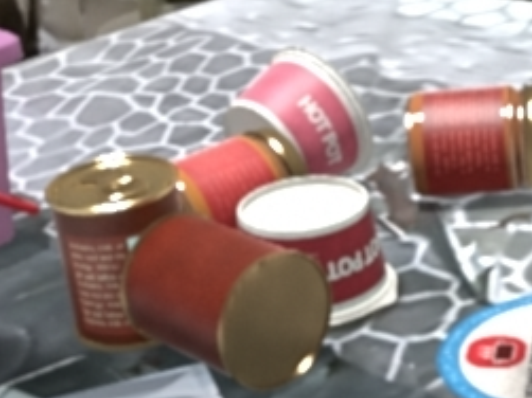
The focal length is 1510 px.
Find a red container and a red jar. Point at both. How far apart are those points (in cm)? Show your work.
Red container: at (92, 263), depth ≈ 59.4 cm
Red jar: at (454, 140), depth ≈ 67.5 cm
Difference in the image plane ≈ 16.2 cm
Depth difference = 67.5 - 59.4 = 8.1 cm
Straight-line distance = sqrt(difference in the image plane^2 + depth difference^2) = sqrt(16.2^2 + 8.1^2) = 18.1 cm
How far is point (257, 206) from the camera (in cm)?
63.0
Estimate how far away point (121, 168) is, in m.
0.618
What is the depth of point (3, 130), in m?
0.704
